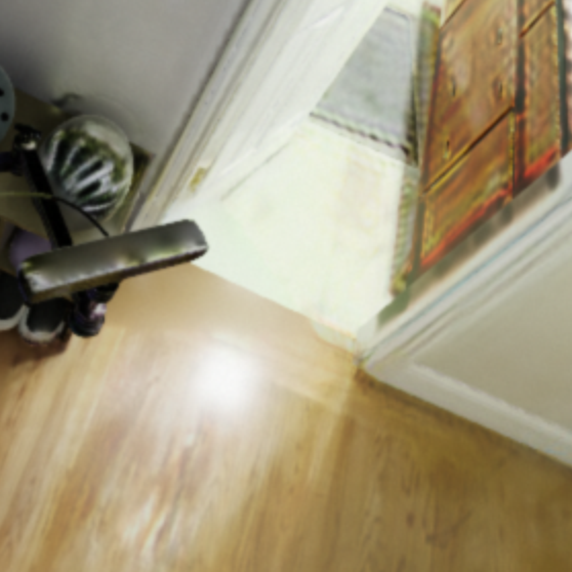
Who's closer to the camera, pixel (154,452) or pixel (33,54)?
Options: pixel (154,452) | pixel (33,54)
pixel (33,54)
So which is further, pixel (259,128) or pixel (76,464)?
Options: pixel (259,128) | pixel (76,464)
pixel (259,128)
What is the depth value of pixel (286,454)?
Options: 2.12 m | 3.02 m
2.12 m
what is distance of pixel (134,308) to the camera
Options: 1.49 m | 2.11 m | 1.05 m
2.11 m
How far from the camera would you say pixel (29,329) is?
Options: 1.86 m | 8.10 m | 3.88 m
1.86 m
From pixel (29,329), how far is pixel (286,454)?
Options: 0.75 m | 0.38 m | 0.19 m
0.75 m
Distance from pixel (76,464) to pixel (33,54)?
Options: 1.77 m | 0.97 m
0.97 m
